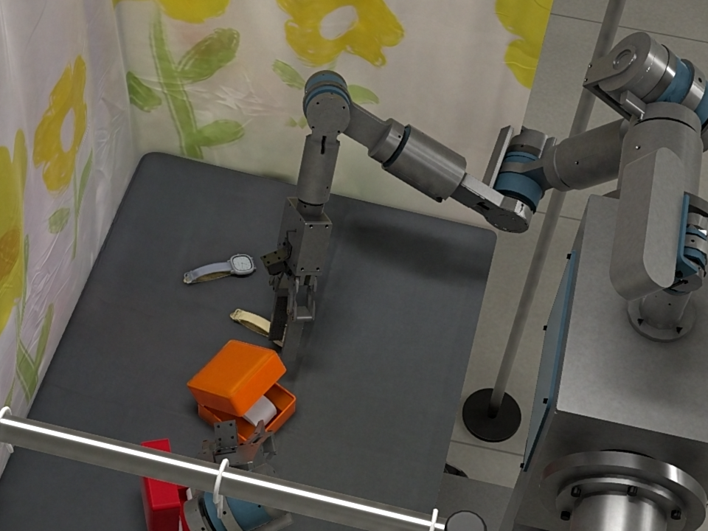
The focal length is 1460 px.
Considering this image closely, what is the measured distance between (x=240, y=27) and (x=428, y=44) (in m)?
0.269

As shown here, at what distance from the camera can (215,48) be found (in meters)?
2.103

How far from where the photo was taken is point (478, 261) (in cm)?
226.0

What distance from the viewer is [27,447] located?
958 mm

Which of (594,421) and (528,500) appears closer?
(594,421)

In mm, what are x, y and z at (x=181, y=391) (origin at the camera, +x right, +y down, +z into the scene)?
(-249, 182, 2103)

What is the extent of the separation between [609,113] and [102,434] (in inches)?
69.01

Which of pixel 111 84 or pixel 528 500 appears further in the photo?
pixel 111 84

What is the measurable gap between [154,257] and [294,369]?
0.951ft

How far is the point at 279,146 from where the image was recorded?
2250 mm

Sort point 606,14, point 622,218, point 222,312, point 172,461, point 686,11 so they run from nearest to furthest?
point 172,461 → point 622,218 → point 606,14 → point 222,312 → point 686,11

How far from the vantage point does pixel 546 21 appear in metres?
1.889

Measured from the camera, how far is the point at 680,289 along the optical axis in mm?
1397

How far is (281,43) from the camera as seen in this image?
6.754ft

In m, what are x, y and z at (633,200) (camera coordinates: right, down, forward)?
(0.263, -0.061, 1.378)

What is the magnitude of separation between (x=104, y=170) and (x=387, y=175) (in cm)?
43.5

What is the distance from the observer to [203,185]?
7.570 feet

